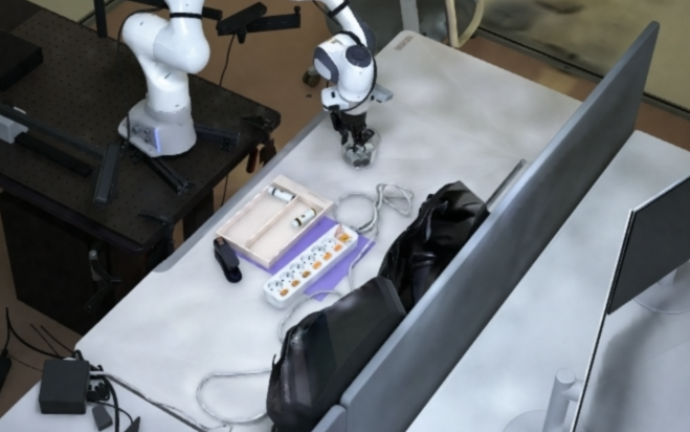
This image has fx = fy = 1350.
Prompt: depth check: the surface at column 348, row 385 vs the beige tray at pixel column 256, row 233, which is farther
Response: The beige tray at pixel column 256, row 233

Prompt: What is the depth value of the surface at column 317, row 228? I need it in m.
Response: About 3.66 m

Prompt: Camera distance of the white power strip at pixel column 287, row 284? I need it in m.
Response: About 3.45 m

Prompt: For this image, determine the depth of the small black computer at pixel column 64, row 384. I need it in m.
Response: About 3.19 m

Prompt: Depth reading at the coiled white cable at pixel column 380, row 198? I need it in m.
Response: About 3.71 m

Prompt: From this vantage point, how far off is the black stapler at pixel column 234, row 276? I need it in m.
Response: About 3.50 m

